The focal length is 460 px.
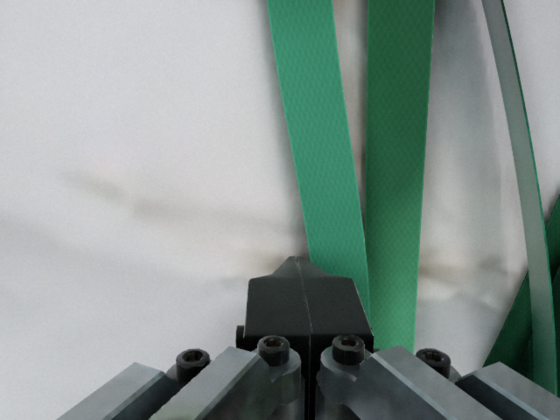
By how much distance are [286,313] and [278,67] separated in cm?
6.3

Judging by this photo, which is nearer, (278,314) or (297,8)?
(278,314)

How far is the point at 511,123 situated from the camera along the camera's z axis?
122mm

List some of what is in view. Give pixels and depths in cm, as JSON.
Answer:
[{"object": "long green strip", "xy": [329, 225], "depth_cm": 13.0}]

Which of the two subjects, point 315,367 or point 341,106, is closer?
point 315,367

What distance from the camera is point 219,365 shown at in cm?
6.3

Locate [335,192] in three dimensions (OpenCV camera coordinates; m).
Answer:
(0.015, -0.005, 0.127)

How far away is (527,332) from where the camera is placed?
0.15 m

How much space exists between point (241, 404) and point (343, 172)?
0.08m

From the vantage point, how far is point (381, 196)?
0.13m

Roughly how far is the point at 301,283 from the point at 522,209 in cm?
7.1

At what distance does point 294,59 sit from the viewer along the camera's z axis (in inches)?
4.63

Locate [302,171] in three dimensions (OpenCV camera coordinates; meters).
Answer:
(0.006, -0.011, 0.126)

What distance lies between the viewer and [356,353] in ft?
0.24

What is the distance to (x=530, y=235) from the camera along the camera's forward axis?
0.13 metres

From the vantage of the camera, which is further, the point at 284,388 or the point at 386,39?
the point at 386,39

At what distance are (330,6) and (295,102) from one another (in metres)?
0.03

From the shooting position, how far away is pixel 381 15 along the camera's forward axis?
11.5 cm
